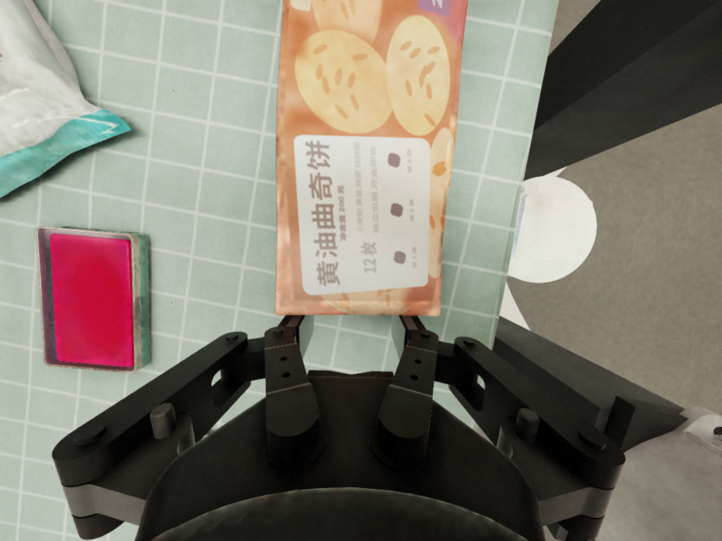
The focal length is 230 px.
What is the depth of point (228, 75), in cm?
19.3
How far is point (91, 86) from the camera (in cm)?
19.6
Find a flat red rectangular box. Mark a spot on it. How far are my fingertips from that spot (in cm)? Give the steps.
Where the fingertips would meet: at (352, 320), depth ≈ 15.2 cm
Flat red rectangular box: at (103, 318), depth ≈ 20.2 cm
Ahead = object depth - fingertip depth = 20.2 - 15.2 = 5.0 cm
Right of the fingertips ≈ -21.7 cm
Down from the fingertips ≈ 1.0 cm
Distance = √(ahead² + right² + down²) = √(5.0² + (-21.7)² + 1.0²) = 22.3 cm
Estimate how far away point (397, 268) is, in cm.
13.0
